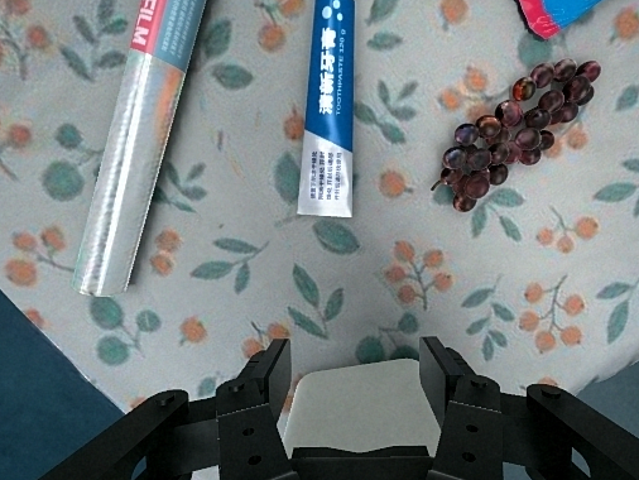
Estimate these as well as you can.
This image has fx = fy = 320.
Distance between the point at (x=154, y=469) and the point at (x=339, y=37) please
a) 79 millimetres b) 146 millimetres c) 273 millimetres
c
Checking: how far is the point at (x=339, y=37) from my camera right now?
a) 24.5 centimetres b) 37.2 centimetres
a
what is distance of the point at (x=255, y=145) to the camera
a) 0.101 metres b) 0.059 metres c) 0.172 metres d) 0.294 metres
d
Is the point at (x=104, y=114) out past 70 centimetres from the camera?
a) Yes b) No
b
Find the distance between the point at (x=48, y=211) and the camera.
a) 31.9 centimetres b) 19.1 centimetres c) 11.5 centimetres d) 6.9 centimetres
a
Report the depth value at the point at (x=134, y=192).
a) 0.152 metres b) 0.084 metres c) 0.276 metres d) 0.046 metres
c
